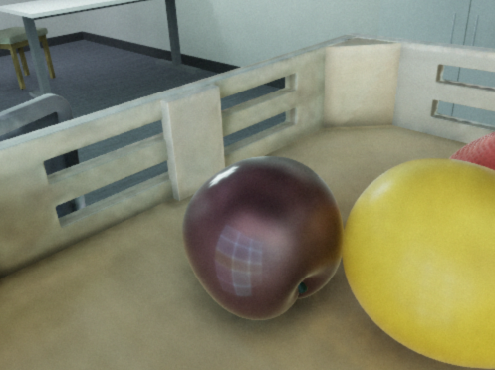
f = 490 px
gripper opening for the dark purple plum ... 5 cm
